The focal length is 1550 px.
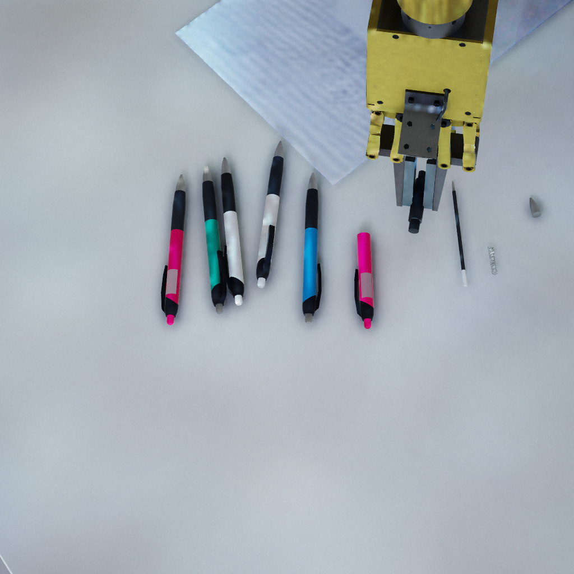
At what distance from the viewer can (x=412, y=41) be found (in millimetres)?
1016

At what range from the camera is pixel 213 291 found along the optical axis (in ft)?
4.068

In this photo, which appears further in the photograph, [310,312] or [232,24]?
[232,24]

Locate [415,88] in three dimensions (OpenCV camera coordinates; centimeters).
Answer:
(8.8, -13.7, 106.2)

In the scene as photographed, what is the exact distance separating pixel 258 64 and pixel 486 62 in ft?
1.194

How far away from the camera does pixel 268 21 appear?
4.485ft

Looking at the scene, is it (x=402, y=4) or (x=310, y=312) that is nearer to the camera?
(x=402, y=4)

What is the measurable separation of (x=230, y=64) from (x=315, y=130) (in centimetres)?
10.1

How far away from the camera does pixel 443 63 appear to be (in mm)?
1031

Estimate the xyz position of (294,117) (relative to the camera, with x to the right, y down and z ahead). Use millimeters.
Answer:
(6, -144, 1321)

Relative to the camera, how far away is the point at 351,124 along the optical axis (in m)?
1.316

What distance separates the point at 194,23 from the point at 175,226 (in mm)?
210

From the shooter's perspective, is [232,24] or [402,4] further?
[232,24]

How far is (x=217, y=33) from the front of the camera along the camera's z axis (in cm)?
136.3

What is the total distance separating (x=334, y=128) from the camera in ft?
4.312

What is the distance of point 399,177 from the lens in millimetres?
1187

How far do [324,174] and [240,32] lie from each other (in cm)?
16.4
